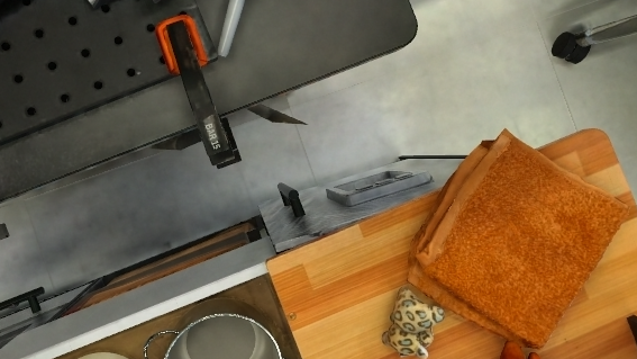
**Question:** Checking: how far is the leopard print plush at column 415, row 329 from the orange towel at column 537, row 214?
A) 177 mm B) 113 mm
**Answer:** A

**Question:** Not the length, the width: how wide is the orange towel?
A) 171 mm B) 81 mm C) 39 mm
**Answer:** A

